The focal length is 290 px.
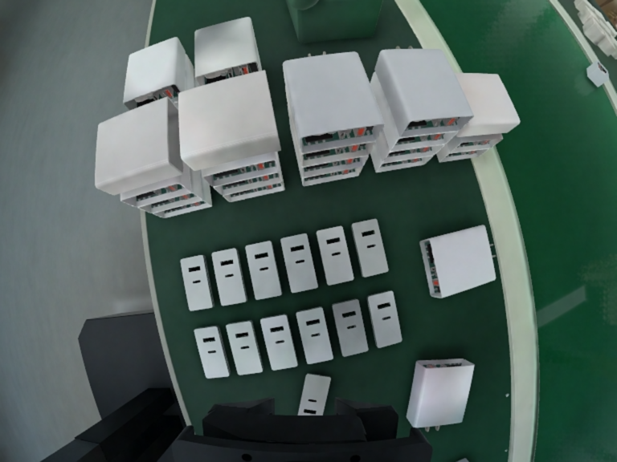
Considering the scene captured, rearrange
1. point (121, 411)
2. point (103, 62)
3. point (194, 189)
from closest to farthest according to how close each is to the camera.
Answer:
1. point (194, 189)
2. point (121, 411)
3. point (103, 62)

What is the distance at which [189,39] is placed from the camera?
294mm

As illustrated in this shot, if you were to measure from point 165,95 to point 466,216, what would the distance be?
0.306 meters

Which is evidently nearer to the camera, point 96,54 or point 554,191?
point 554,191

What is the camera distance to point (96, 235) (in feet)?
3.295

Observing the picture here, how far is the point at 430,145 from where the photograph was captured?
8.51 inches

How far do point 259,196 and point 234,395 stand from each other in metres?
0.192

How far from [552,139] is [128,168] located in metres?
0.469

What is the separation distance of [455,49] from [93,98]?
1598 mm

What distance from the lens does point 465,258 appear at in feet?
0.756

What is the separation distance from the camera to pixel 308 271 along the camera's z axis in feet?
0.815

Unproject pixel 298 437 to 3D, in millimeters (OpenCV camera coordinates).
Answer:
(-4, 82, 95)

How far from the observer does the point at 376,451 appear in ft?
0.273

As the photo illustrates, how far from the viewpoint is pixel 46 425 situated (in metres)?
0.859

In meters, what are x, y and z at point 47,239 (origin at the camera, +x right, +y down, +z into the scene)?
(-1.258, 0.041, 1.001)

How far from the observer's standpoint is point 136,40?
3.772ft

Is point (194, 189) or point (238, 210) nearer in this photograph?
point (194, 189)
